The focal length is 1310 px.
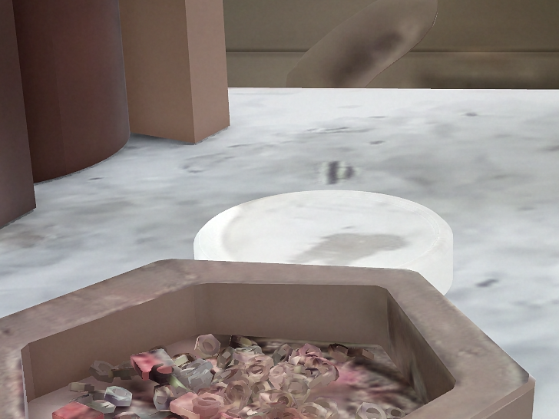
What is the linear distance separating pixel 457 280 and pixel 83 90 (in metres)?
0.170

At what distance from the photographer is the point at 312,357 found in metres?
0.266

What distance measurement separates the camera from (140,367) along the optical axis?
10.26 inches

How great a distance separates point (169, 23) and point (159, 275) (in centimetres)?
22.2

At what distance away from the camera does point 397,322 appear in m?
0.268

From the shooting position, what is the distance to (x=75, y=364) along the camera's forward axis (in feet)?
0.885

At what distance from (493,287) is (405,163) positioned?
0.114 meters

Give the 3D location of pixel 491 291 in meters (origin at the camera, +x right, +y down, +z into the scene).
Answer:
(0.059, 0.023, 0.366)

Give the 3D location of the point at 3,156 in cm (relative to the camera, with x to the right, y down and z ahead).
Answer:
(-8.9, -1.7, 42.6)

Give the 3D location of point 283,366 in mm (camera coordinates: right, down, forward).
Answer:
(1, 31, 257)

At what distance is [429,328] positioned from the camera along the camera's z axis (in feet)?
0.836

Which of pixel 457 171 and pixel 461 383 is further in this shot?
pixel 457 171

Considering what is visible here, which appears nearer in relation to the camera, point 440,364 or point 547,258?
point 440,364

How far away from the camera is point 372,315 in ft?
0.911

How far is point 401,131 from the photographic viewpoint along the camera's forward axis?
0.511 meters

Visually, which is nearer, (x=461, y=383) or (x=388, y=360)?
(x=461, y=383)

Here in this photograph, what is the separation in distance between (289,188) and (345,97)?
117mm

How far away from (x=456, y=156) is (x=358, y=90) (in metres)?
0.100

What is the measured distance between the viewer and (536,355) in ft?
1.077

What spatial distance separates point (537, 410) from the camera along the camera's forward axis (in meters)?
0.302

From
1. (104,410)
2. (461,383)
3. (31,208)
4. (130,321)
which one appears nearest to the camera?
(461,383)

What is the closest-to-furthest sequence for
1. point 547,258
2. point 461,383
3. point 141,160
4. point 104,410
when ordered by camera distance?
point 461,383 < point 104,410 < point 547,258 < point 141,160

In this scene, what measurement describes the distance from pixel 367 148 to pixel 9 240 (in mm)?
144
